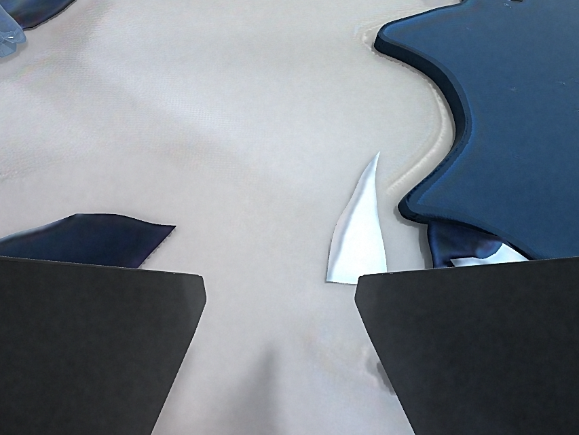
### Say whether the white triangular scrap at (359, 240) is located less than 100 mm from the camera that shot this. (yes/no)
no

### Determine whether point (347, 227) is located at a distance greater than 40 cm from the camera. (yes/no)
no

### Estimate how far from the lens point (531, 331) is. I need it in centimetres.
2.9 cm

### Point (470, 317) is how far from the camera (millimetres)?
37 mm

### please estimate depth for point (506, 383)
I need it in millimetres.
32 mm

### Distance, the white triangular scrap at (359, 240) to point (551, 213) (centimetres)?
15.0 cm

